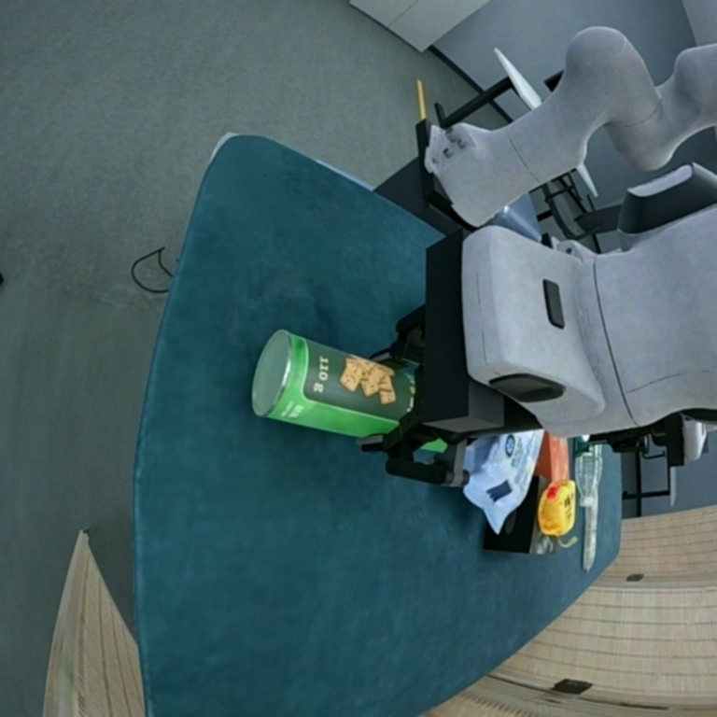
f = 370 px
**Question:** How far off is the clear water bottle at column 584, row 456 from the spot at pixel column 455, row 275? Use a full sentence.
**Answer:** The Euclidean distance from the spot at pixel column 455, row 275 to the clear water bottle at column 584, row 456 measures 29.0 inches.

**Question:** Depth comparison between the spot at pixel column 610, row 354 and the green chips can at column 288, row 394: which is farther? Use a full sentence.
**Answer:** As for the spot at pixel column 610, row 354 and the green chips can at column 288, row 394, the farther away is the green chips can at column 288, row 394.

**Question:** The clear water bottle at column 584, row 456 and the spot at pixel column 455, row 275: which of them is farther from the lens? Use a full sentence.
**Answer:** Comparing the clear water bottle at column 584, row 456 with the spot at pixel column 455, row 275, the object at greater depth is the clear water bottle at column 584, row 456.

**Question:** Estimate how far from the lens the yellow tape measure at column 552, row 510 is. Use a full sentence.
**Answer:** From where the picture was taken, the yellow tape measure at column 552, row 510 is about 15.6 inches away.

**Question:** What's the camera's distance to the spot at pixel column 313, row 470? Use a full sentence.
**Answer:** The scene depth at the spot at pixel column 313, row 470 is 12.4 inches.

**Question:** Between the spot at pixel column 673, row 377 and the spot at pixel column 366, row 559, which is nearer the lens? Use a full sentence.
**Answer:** Checking the spot at pixel column 366, row 559 against the spot at pixel column 673, row 377, the one with less depth is the spot at pixel column 673, row 377.

